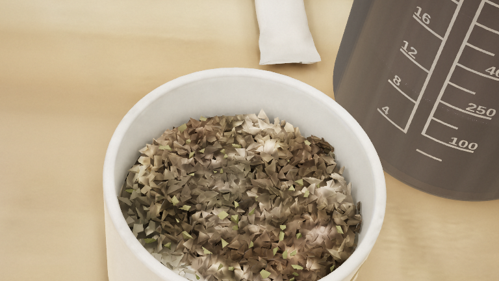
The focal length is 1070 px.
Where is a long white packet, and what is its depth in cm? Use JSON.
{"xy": [285, 32], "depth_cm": 39.7}
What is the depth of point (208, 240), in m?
0.305
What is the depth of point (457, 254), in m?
0.361
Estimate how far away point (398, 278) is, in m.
0.352
